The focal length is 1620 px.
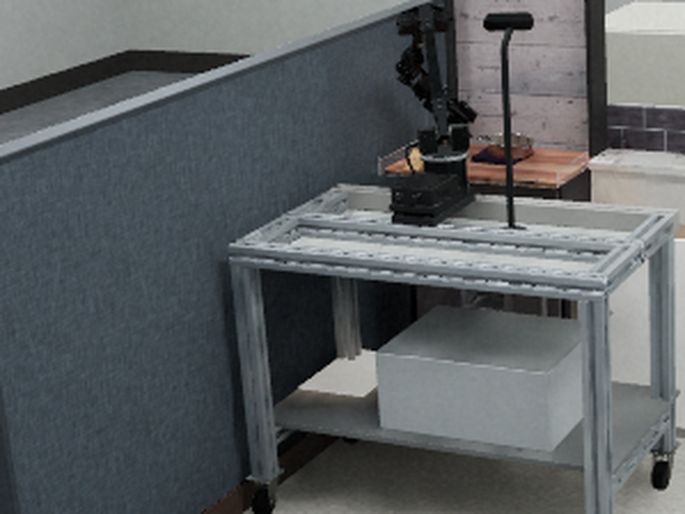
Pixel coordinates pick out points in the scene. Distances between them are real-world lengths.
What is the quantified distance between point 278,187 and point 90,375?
64.4cm

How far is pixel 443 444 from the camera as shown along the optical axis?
2.99 metres

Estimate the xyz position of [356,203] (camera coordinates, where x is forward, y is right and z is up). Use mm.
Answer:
(3334, 29, 111)

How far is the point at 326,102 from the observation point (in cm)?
335.8

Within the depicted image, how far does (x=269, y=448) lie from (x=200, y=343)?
0.861 feet

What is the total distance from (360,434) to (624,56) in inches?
55.15

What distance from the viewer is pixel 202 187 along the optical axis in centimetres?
300.5

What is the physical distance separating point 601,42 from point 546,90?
164 mm

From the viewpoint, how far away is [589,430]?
109.15 inches

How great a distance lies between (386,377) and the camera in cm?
303.0

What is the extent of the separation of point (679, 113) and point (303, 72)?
31.45 inches

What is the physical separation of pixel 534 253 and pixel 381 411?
425 millimetres

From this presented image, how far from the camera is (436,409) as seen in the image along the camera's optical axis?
299.7 cm

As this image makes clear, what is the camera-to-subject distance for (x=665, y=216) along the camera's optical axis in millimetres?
2996

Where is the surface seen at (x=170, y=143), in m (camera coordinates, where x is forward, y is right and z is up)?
(2.908, -0.305, 0.201)

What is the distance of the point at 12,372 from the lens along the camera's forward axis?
260.0 cm

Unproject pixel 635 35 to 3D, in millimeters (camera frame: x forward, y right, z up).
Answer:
(3943, 718, 542)

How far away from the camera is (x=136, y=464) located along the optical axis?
2903 mm
